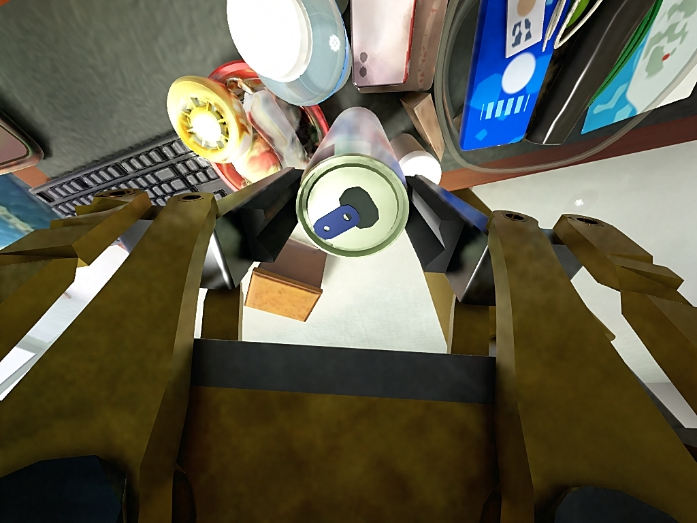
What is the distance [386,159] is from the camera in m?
0.089

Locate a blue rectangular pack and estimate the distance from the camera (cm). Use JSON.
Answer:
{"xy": [495, 105], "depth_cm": 21.7}

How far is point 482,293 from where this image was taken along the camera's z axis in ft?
0.195

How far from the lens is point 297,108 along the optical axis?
0.252 metres

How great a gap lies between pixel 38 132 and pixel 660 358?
0.640m

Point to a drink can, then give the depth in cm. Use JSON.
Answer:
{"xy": [344, 219], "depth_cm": 10.1}

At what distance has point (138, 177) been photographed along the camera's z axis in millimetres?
332

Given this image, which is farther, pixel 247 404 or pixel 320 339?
pixel 320 339

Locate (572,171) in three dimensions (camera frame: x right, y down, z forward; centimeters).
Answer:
(91.4, -36.9, 82.6)

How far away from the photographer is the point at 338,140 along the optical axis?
0.311ft

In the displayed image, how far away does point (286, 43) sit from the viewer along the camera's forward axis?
8.8 centimetres

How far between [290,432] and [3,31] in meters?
0.558

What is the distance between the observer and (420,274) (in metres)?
1.263

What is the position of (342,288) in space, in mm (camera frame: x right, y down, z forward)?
(-40, 184, 1382)

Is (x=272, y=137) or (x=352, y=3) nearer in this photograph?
(x=352, y=3)

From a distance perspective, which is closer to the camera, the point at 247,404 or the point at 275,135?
the point at 247,404

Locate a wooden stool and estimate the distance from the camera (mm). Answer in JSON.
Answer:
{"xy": [301, 283], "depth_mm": 910}

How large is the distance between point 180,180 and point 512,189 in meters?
1.151

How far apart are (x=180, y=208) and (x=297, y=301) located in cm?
97.9

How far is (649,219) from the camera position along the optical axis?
0.954 meters
